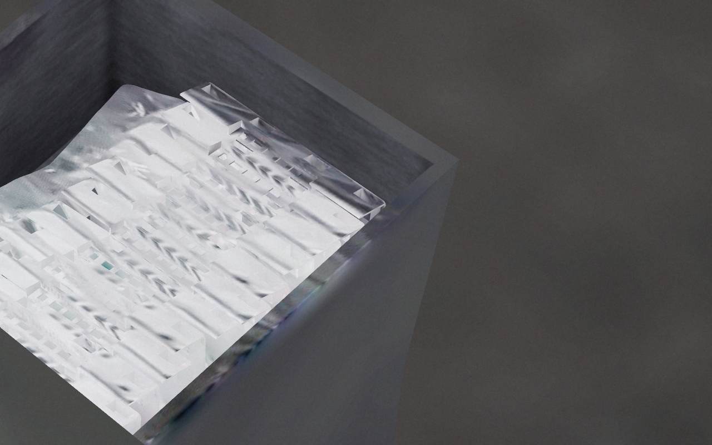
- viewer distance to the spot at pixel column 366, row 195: 2.67m
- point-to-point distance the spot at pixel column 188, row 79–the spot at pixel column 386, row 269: 0.31m
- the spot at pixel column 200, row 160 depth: 2.66m
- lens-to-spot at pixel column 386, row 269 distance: 2.62m
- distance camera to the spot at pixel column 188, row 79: 2.78m
